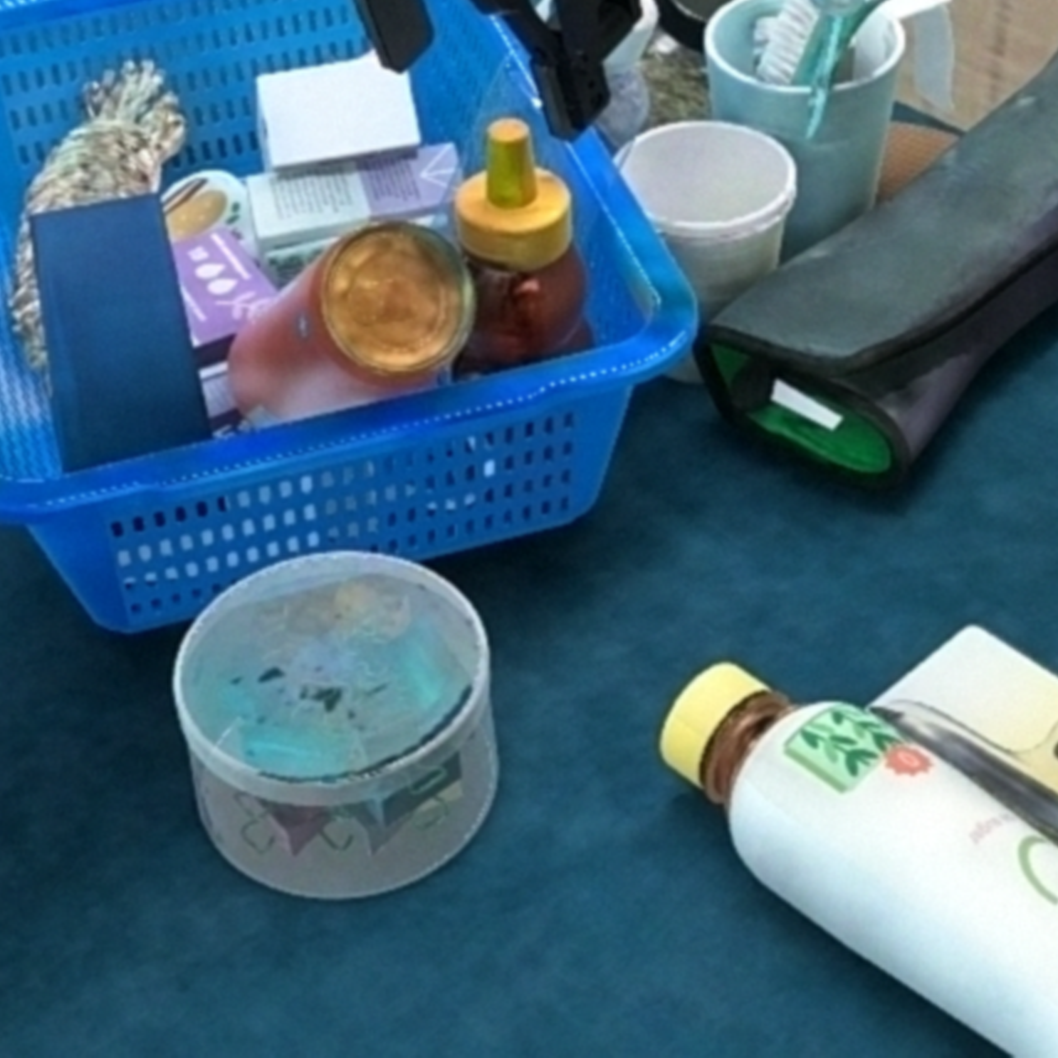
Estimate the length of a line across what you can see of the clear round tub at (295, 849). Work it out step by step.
True span: about 9.6 cm
Edges: (208, 831), (496, 784)
Span in pixels = sqrt((496 - 208)^2 + (831 - 784)^2) = 292 px
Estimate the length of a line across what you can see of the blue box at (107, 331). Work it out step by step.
True span: about 5.3 cm
Edges: (44, 344), (187, 315)
Span in pixels = sqrt((187 - 44)^2 + (344 - 315)^2) = 146 px
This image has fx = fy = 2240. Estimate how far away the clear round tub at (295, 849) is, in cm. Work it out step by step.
Depth = focal length * true span / span in pixels = 2240 * 9.6 / 292 = 73.6 cm
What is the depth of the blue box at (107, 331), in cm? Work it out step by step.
Depth = focal length * true span / span in pixels = 2240 * 5.3 / 146 = 81.3 cm
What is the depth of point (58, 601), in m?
0.84
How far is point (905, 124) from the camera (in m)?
1.05
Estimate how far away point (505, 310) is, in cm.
79.4
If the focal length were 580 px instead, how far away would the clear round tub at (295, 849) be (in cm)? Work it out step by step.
Depth = focal length * true span / span in pixels = 580 * 9.6 / 292 = 19.1 cm
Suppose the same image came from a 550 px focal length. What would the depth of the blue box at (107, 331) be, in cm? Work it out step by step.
Depth = focal length * true span / span in pixels = 550 * 5.3 / 146 = 20.0 cm
